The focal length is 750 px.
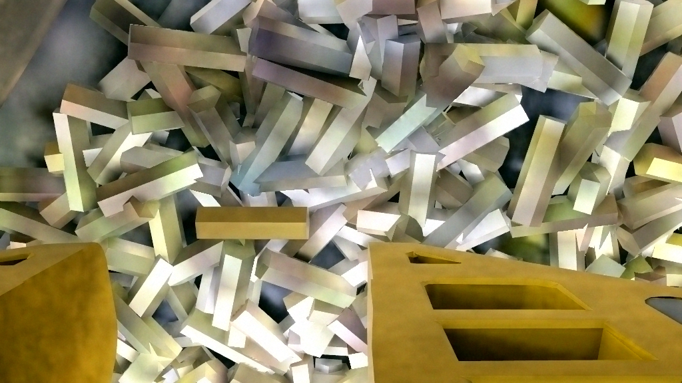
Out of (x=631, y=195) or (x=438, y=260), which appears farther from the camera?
(x=631, y=195)

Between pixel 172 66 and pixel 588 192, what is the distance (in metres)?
0.052

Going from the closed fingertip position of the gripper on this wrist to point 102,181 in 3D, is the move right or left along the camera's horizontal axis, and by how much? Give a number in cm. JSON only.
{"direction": "left", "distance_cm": 1.8}

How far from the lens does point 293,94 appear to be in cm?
9.0

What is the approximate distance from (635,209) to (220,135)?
2.02 inches

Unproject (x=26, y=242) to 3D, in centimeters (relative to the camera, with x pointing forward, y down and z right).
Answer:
(10.0, 0.7, -4.2)

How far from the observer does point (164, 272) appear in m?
0.098

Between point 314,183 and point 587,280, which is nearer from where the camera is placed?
point 587,280

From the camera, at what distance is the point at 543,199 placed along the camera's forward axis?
90 millimetres

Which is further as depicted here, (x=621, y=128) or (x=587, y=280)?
(x=621, y=128)

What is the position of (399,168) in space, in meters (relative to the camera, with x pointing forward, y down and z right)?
(0.088, -0.003, 0.007)

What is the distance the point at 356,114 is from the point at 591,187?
0.030 meters

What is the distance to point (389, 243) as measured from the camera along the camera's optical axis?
7.9cm

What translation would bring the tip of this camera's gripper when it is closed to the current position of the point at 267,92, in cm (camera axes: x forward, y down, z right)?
(0.3, -2.2, 0.3)

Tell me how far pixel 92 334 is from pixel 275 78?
3.4 cm

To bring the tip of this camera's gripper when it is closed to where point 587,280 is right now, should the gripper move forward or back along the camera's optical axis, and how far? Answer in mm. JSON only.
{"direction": "back", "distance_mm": 24}

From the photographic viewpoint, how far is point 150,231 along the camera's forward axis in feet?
0.323

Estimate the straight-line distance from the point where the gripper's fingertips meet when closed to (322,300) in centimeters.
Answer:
1.6

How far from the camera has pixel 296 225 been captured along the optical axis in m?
0.087

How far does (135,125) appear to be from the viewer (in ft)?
0.290

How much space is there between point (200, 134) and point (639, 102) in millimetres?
52

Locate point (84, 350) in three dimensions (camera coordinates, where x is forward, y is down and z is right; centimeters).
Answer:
(7.6, 1.6, -2.6)

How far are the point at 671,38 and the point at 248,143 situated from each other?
0.052 m

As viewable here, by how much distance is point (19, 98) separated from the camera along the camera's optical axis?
99mm

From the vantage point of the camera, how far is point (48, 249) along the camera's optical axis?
0.076 m
